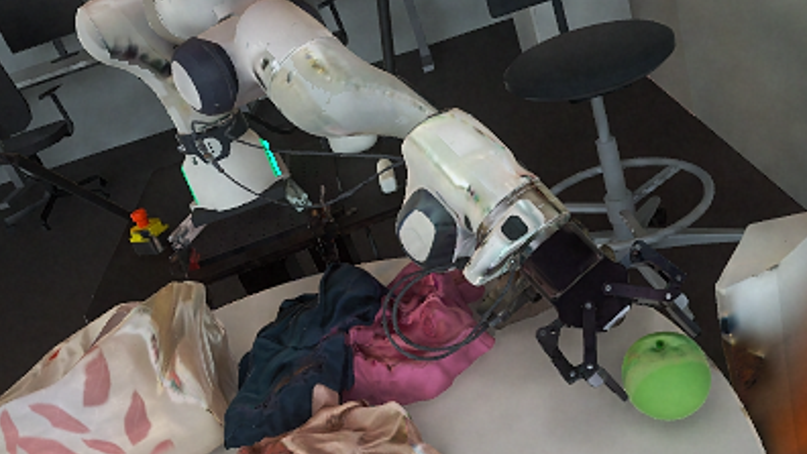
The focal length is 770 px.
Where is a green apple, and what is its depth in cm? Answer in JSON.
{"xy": [661, 361], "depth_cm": 68.5}
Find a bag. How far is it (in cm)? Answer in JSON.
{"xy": [64, 438], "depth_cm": 81.8}
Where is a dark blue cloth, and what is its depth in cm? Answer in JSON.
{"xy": [282, 385], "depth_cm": 85.5}
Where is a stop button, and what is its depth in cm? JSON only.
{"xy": [141, 239], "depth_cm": 138.1}
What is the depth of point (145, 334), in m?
0.86
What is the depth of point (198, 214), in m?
1.35
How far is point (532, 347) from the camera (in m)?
0.88
